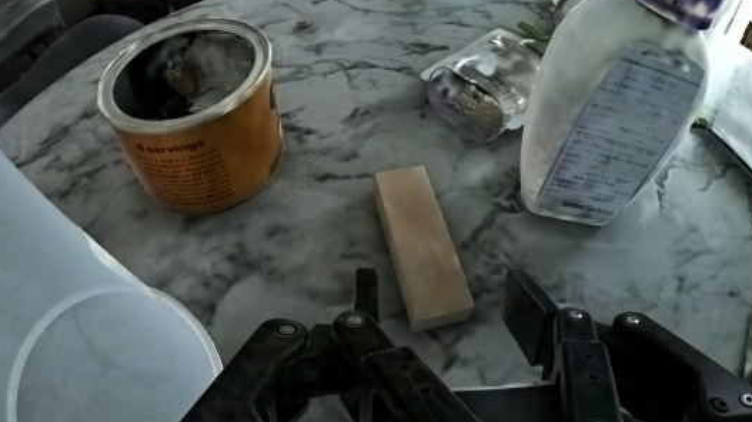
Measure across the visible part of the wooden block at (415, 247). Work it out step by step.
Physical size ≈ 2.7 cm
Endpoints: (391, 254), (450, 238)
Size in the image = √((450 − 391)² + (254 − 238)²) = 61 px
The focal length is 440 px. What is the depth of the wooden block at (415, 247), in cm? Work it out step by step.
Distance from the camera = focal length × physical size ÷ size in the image = 440 × 2.7 ÷ 61 = 19.5 cm
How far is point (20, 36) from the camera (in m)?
0.90
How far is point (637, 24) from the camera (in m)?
0.12
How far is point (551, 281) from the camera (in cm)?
19.0
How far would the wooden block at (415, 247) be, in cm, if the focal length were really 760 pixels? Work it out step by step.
Distance from the camera = focal length × physical size ÷ size in the image = 760 × 2.7 ÷ 61 = 33.6 cm
